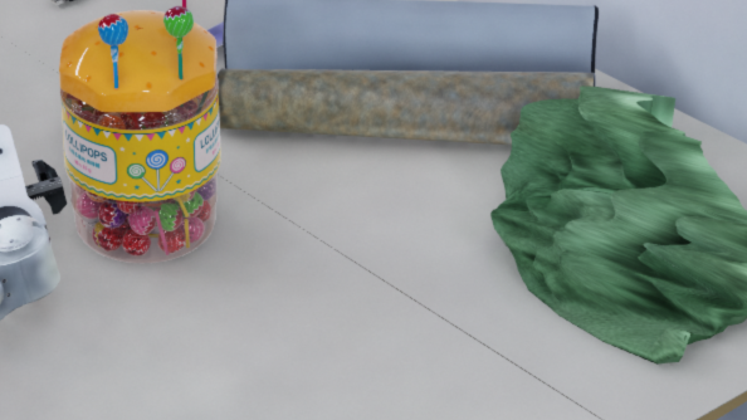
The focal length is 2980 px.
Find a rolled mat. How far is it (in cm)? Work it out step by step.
Position in the image: (309, 74)
Endpoints: (225, 63), (595, 76)
Span in the image = sqrt((595 - 225)^2 + (76 - 63)^2) = 370 px
Real span: about 37.3 cm
Distance from the camera = focal length * real span / span in the image = 2980 * 37.3 / 370 = 300.4 cm
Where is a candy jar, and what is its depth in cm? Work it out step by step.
Position in the image: (112, 160)
Endpoints: (68, 176), (219, 166)
Span in the image = sqrt((219 - 68)^2 + (176 - 166)^2) = 151 px
Real span: about 14.1 cm
Distance from the camera = focal length * real span / span in the image = 2980 * 14.1 / 151 = 278.3 cm
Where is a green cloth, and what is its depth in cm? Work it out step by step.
Position in the image: (644, 245)
Endpoints: (530, 291), (708, 163)
Span in the image = sqrt((708 - 530)^2 + (291 - 163)^2) = 219 px
Real span: about 20.5 cm
Distance from the camera = focal length * real span / span in the image = 2980 * 20.5 / 219 = 278.9 cm
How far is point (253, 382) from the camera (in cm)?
262.8
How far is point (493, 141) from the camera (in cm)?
291.6
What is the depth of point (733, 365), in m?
2.618
